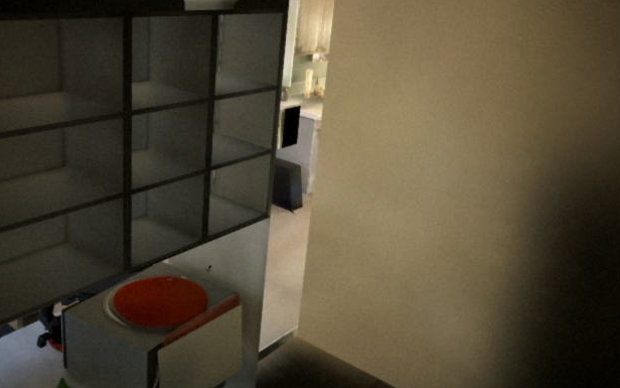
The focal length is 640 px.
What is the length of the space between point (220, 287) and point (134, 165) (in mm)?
814

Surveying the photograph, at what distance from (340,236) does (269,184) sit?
1416 mm

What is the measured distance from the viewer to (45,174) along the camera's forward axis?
2018 mm

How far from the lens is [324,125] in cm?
376.4

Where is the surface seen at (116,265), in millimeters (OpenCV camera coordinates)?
(-620, 229, 2059)

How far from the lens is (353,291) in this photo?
3.928 m

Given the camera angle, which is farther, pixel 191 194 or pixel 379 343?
pixel 379 343

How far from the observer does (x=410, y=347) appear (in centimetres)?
377.5

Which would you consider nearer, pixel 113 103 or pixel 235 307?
pixel 113 103

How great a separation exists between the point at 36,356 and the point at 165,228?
2.930 feet

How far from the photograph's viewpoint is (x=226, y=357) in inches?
104.91

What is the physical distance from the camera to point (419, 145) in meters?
3.428

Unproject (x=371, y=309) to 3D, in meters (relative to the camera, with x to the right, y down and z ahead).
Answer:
(0.373, 0.698, 3.878)

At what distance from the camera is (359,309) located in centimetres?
393.4

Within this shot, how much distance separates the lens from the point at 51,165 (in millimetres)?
2060

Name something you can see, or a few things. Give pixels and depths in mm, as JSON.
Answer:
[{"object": "red round mat", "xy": [162, 299], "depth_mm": 2626}, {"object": "rectangular panel", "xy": [191, 360], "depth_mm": 2486}]

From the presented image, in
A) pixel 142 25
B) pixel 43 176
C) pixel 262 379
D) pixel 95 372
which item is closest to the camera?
pixel 43 176

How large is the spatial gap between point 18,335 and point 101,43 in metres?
1.588
